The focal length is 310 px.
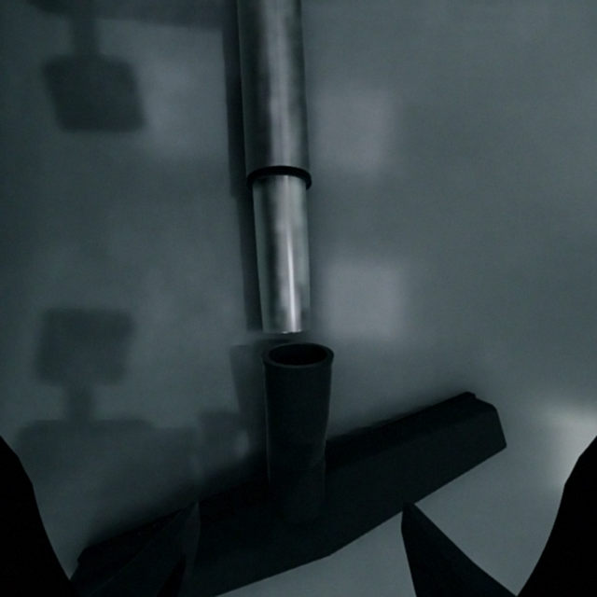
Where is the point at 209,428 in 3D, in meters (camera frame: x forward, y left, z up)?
(0.201, 0.058, -0.085)

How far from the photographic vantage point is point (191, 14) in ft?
0.668

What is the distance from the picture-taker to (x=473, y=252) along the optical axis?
240 mm

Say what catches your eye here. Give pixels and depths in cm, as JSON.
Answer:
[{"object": "silver metal vacuum wand", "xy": [281, 102], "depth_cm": 17.3}, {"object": "black floor nozzle", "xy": [298, 486], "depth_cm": 17.2}]

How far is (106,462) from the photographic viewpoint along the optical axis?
0.189 meters

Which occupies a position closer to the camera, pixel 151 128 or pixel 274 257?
pixel 274 257

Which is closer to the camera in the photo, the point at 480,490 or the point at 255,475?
the point at 255,475

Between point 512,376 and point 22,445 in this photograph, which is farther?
point 512,376

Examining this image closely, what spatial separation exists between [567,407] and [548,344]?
54mm

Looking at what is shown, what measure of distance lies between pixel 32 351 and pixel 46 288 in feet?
0.124

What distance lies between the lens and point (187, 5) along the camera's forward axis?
203mm

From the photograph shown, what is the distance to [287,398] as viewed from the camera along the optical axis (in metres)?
0.154

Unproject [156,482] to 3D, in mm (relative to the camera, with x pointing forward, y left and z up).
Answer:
(194, 90, -116)

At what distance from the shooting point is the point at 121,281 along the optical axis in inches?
7.59

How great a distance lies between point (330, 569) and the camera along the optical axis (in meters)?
0.214

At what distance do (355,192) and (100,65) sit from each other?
18.2 cm

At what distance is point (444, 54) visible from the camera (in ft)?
0.781

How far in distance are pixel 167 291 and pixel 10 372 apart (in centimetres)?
9.9
